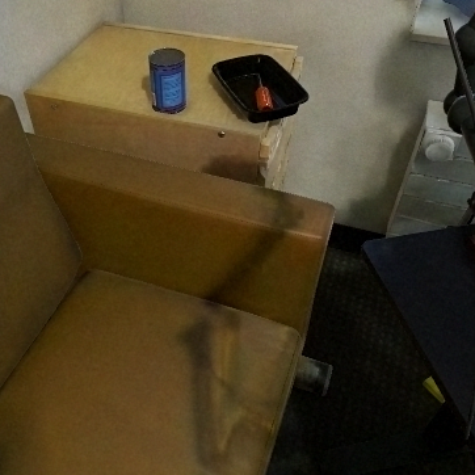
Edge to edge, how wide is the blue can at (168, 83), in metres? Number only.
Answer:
0.069
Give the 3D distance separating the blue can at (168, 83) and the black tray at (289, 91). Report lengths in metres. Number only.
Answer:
0.264
